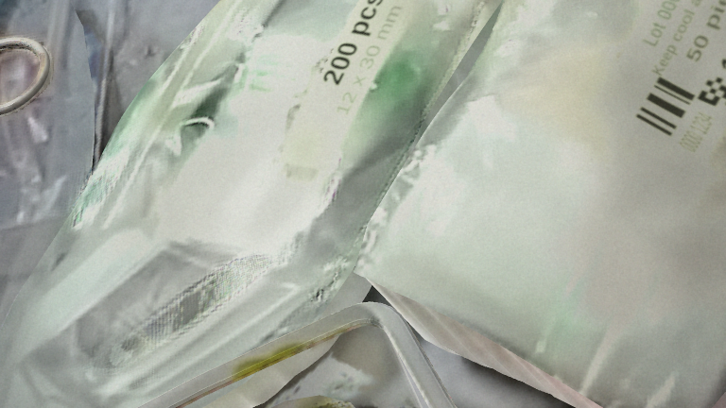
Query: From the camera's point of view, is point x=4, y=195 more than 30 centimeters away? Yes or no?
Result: Yes.
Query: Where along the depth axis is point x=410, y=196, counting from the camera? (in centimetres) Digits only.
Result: 45.1
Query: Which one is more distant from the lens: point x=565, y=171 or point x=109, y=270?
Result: point x=109, y=270
